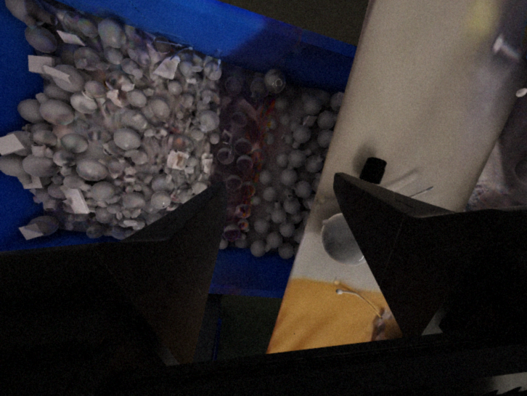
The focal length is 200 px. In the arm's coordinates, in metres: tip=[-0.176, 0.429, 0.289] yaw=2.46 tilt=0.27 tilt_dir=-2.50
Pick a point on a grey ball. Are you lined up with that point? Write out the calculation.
Grey ball: at (276, 80)
Where the gripper would land: (259, 148)
Error right in the picture ≈ 0.037 m
Error up in the picture ≈ 0.113 m
Picture right, in the arm's axes = (cos(yaw), sin(yaw)) = (cos(2.46), sin(2.46)) = (-0.777, 0.630)
Picture up, in the arm's axes = (-sin(yaw), cos(yaw)) = (-0.630, -0.777)
Move = error right · picture right + error up · picture up = 0.037 · (-0.777, 0.630) + 0.113 · (-0.630, -0.777) = (-0.100, -0.064) m
Goal = tip + move = (-0.176, 0.429) + (-0.100, -0.064) = (-0.276, 0.365) m
Length of the move = √((-0.100)² + (-0.064)²) = 0.119 m
Lined up (within 0.02 m)? 0.119 ≥ 0.02, so no
